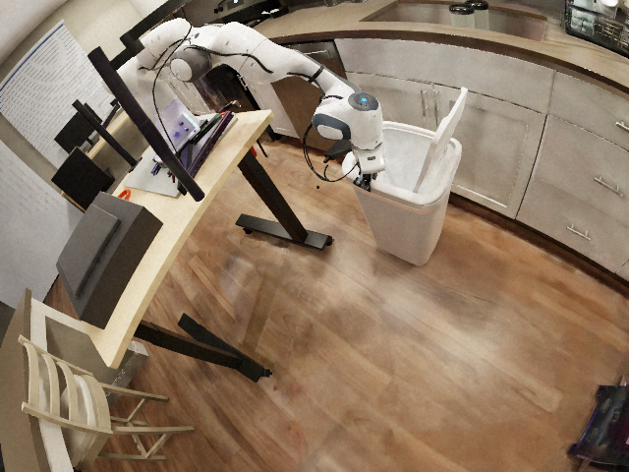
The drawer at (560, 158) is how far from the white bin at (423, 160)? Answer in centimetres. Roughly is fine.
54 centimeters
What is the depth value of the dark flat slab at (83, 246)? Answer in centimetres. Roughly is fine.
66 centimeters
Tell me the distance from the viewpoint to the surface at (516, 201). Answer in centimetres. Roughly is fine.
99 centimeters
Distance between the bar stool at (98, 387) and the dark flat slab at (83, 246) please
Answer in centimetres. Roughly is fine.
70 centimeters
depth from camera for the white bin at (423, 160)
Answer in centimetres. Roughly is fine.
102 centimeters
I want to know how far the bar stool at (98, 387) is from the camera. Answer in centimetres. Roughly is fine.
85 centimeters
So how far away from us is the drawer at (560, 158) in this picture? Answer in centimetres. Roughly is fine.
67 centimeters
